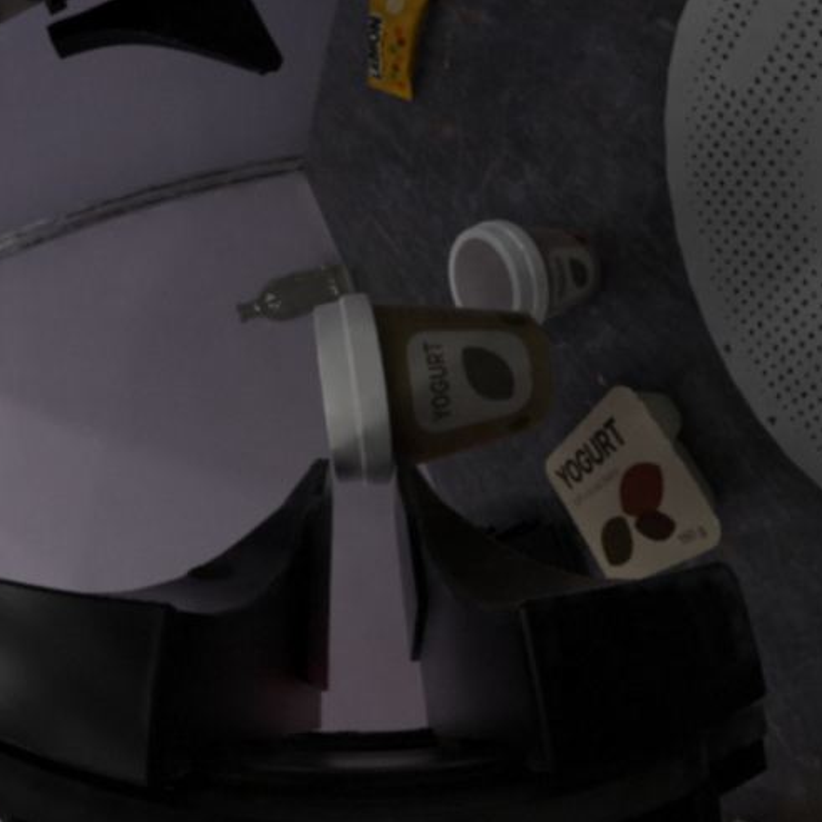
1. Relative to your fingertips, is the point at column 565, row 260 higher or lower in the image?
In the image, the point at column 565, row 260 appears higher than the fingertips.
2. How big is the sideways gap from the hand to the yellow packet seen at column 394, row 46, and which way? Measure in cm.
From here, 3.5 cm to the right.
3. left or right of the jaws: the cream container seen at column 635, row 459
Right, judging by the image.
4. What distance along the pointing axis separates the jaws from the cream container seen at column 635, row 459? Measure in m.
Looks like 0.028 m.
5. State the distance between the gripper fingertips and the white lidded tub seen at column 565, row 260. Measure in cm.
The white lidded tub seen at column 565, row 260 is 16.3 cm away.
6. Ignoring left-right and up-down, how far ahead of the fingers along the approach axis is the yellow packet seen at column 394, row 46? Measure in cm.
Still 34.1 cm.
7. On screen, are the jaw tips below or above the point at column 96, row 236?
In the image, the jaw tips are below the point at column 96, row 236.
